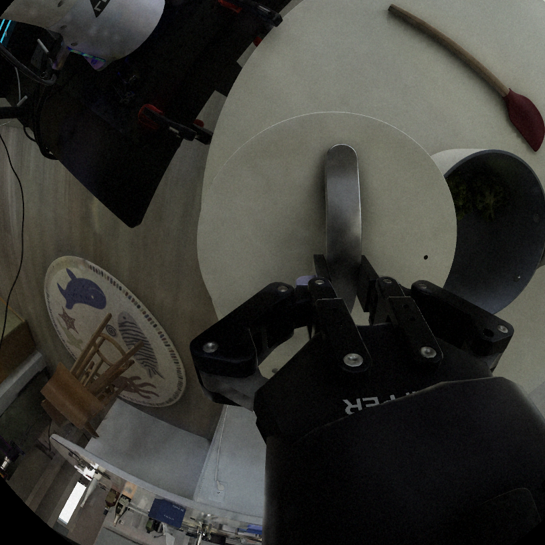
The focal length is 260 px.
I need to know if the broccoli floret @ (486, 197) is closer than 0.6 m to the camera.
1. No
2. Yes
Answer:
2
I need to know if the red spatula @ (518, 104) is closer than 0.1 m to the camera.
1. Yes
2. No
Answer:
2
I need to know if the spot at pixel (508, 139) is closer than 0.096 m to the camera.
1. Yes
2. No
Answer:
2
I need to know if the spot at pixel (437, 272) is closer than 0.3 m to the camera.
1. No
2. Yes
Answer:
2
